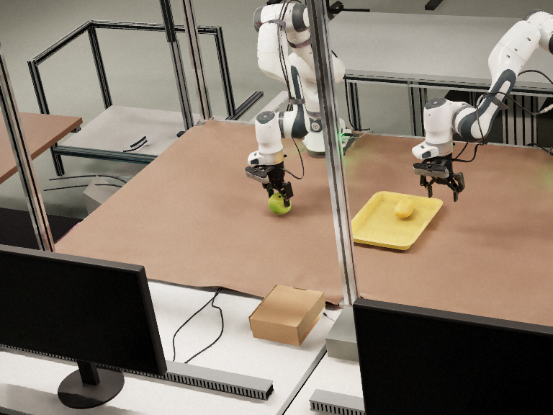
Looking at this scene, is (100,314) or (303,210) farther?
(303,210)

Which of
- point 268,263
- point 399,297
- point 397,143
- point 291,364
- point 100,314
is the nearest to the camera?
point 100,314

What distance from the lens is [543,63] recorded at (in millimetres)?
4822

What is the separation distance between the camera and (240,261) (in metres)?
3.671

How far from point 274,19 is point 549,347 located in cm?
189.1

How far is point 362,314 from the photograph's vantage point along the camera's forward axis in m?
2.536

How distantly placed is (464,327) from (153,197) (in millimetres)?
1997

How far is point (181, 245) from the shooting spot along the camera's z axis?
3823 mm

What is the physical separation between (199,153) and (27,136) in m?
0.915

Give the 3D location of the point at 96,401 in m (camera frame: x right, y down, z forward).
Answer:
(-0.522, 0.564, 3.102)

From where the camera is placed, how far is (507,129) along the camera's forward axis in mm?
4997

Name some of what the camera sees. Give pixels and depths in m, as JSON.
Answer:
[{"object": "green apple", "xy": [276, 201], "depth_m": 3.885}, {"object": "yellow potato", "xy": [405, 212], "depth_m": 3.739}]

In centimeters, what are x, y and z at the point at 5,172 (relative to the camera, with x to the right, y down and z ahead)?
(-115.9, -14.9, 456.3)

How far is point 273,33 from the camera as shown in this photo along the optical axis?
378.4cm

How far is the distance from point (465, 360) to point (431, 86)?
2.623 meters

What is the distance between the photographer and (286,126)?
380.9 cm

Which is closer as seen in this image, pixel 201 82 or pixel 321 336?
pixel 321 336

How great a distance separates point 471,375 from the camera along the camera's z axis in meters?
2.484
